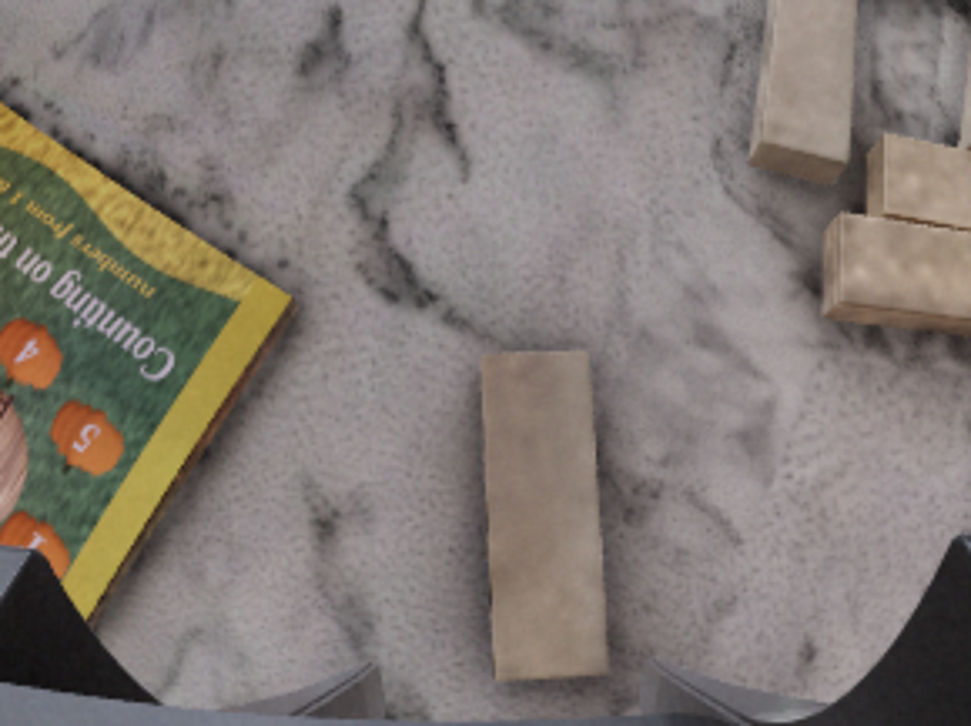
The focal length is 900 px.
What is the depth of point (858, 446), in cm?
21.7
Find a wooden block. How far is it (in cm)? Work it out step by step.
Location: (537, 557)
Opposite edges: (535, 352), (551, 678)
Size in the image = √((551 - 535)² + (678 - 352)²) = 326 px
Real size ≈ 7.5 cm
Depth = focal length · real size / size in the image = 900 · 7.5 / 326 = 20.7 cm
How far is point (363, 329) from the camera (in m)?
0.22
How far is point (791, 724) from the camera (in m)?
0.07
